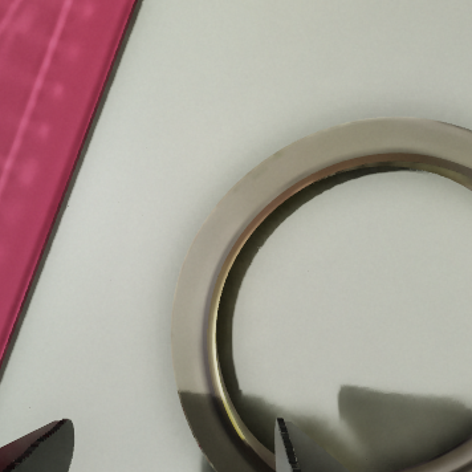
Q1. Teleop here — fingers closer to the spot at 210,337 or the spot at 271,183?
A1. It would be the spot at 210,337.

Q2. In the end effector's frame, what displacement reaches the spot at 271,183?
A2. It's 0.018 m to the right, 0.040 m up and 0.038 m forward in the gripper's frame.

